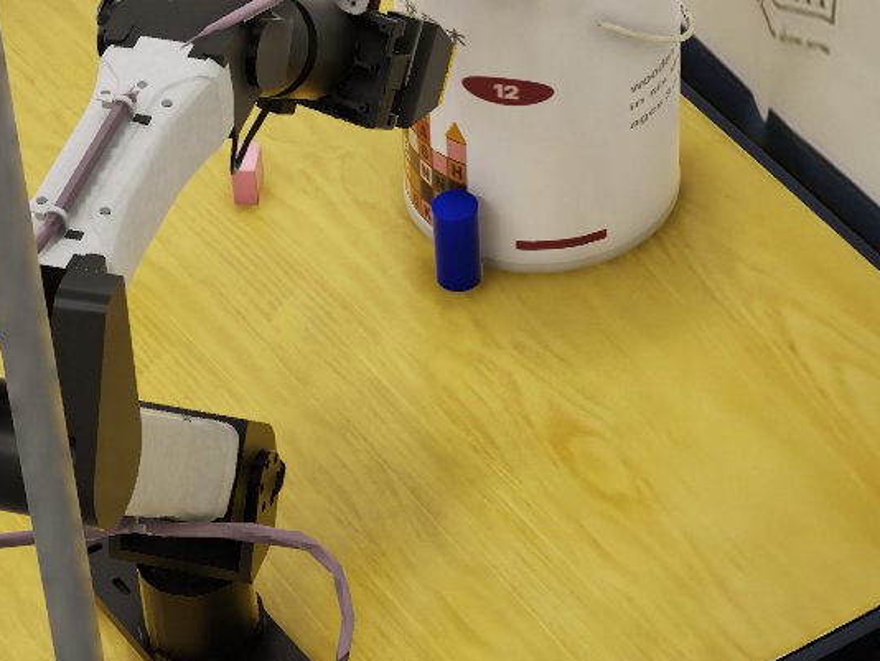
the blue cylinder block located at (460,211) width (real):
0.03 meters.
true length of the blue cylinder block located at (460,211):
0.06 meters.
